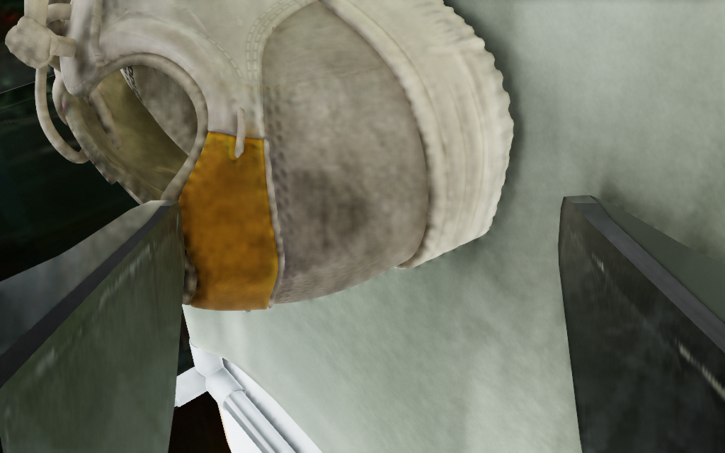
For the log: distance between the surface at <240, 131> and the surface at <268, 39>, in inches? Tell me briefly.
Somewhere around 1in.
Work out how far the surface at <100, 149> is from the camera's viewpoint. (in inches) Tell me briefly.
Looks like 7in.
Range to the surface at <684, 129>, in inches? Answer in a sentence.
The camera is 5in from the surface at <684, 129>.
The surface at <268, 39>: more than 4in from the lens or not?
yes
